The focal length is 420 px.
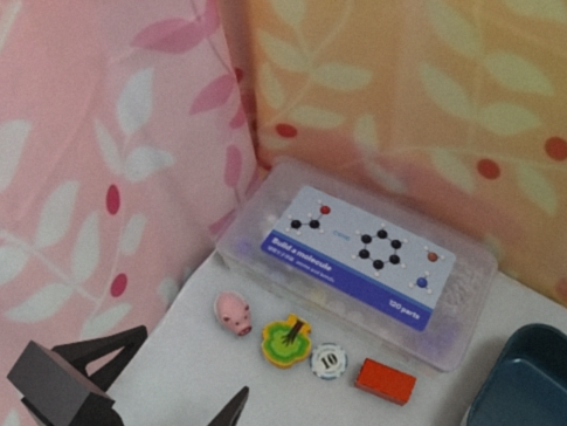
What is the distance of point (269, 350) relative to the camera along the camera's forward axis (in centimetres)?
41.5

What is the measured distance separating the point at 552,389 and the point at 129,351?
1.426 ft

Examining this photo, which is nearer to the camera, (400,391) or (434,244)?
(400,391)

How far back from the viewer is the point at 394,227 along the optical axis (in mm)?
452

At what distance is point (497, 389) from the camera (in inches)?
15.05

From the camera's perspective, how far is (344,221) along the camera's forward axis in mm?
460

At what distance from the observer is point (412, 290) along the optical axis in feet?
1.34

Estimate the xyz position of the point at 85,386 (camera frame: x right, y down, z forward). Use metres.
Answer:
(-0.081, 0.070, 0.149)

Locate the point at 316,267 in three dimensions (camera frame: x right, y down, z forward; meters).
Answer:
(0.034, 0.055, 0.429)

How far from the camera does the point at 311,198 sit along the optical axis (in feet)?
1.58

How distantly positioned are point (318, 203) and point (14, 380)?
1.225 ft

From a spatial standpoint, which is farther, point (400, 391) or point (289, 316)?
point (289, 316)

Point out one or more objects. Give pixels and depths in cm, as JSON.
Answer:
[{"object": "pink pig figurine", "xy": [234, 314], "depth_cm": 42.8}, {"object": "white poker chip", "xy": [324, 358], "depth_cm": 41.8}, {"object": "red block", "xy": [385, 378], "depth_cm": 38.1}, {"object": "clear plastic kit box", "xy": [438, 287], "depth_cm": 40.8}]

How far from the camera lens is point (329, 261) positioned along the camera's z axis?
433mm

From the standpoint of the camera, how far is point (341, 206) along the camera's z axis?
0.47m

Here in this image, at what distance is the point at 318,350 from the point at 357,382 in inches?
2.29

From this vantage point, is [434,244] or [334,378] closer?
[334,378]

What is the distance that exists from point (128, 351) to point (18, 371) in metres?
0.14
